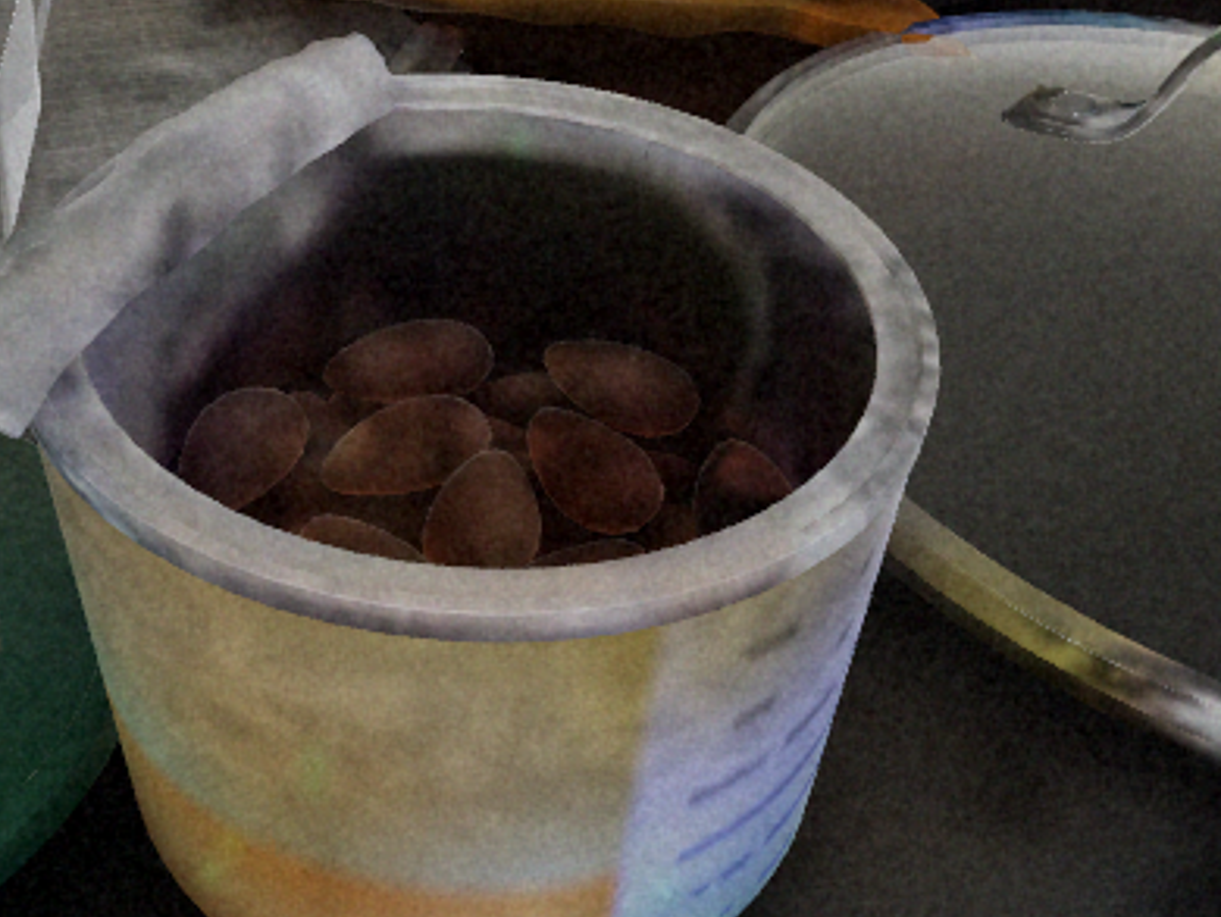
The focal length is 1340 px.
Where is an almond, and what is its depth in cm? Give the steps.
Location: (624, 399)
Endpoints: (548, 347), (691, 419)
Apparent span = √((691 − 548)² + (419 − 347)²) = 160 px
Real span ≈ 2.0 cm
Depth = focal length × real span ÷ apparent span = 1340 × 2.0 ÷ 160 = 16.8 cm
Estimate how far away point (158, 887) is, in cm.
14.2
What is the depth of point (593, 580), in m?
0.097
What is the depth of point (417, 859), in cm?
11.4
